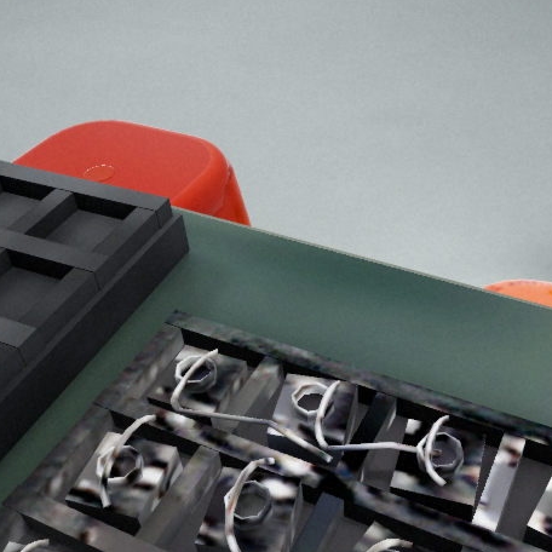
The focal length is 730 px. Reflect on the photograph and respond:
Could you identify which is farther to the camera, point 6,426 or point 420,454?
point 6,426

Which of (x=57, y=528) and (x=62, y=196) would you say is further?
(x=62, y=196)

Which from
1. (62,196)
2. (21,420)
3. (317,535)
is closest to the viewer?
(317,535)

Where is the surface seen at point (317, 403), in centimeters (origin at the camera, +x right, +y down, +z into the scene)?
(1.5, 4.4, 25.3)

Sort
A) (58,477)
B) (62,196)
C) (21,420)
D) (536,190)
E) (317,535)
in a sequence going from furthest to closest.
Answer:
1. (536,190)
2. (62,196)
3. (21,420)
4. (58,477)
5. (317,535)

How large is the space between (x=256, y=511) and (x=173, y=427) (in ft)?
0.160

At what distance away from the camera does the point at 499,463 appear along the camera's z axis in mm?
232

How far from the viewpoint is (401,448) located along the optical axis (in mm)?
232

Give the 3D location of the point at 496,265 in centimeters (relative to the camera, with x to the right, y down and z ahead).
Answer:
(45.3, -2.2, 148.3)

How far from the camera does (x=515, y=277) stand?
4.756ft

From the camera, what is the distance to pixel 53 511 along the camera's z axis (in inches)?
9.20

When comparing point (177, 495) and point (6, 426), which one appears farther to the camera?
point (6, 426)

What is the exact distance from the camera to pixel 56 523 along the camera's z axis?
230mm

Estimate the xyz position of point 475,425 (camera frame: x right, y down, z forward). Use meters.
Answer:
(0.068, 0.051, 0.246)

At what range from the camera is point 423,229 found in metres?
1.600

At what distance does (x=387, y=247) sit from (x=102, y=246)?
128.9cm

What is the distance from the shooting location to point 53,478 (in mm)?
247

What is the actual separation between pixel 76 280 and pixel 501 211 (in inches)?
57.60

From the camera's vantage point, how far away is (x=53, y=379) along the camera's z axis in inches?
11.17

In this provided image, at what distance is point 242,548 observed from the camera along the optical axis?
21.4cm

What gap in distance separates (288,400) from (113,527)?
0.234 ft

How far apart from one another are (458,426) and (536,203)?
4.918ft

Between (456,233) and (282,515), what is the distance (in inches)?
56.03
